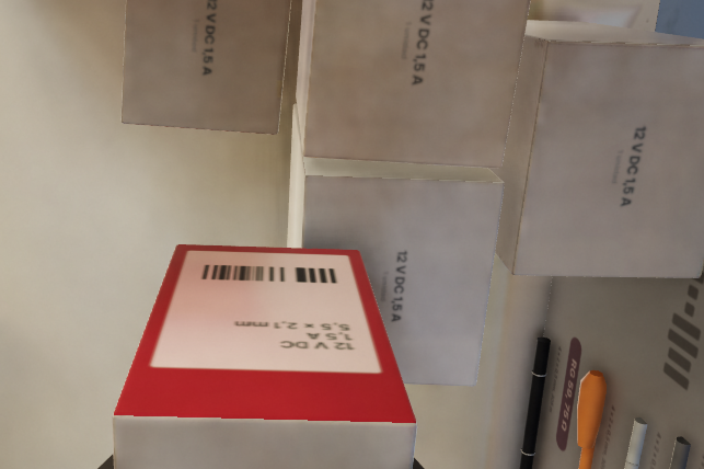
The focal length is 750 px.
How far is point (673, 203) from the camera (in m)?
0.240
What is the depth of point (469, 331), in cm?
25.5
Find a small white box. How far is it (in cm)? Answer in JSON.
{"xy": [182, 30], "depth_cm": 25.2}
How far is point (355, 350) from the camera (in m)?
0.166
